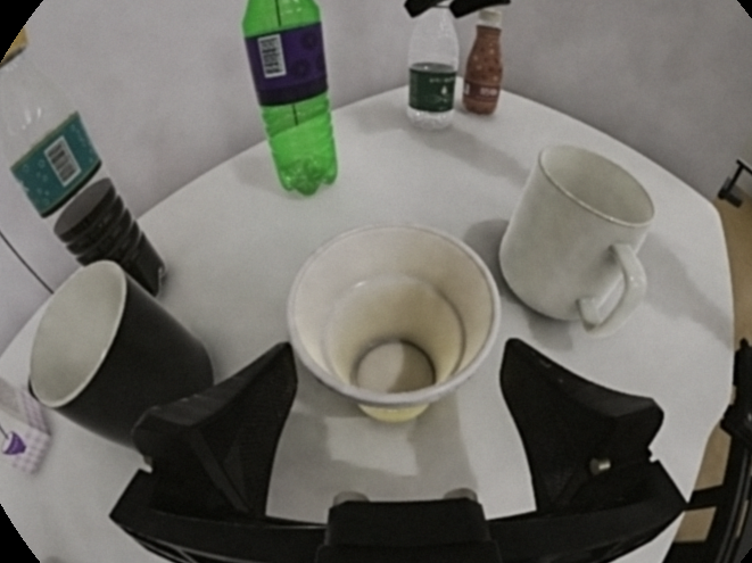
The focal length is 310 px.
Estimate how far the green soda bottle near (x=278, y=68) lies from the black mug near (x=151, y=355) in the physical scene. (in m) Answer in JSON.
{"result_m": 0.199}
How much jaw opening does the paper cup near (x=379, y=322) require in m? Answer in JSON.
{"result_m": 0.071}
How much distance separates the camera from the brown coffee bottle near (x=487, y=33) in m? Answer in JSON.
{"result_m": 0.302}
Estimate how far from the lens the green soda bottle near (x=278, y=68) is. (in m) Answer in JSON.
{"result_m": 0.173}
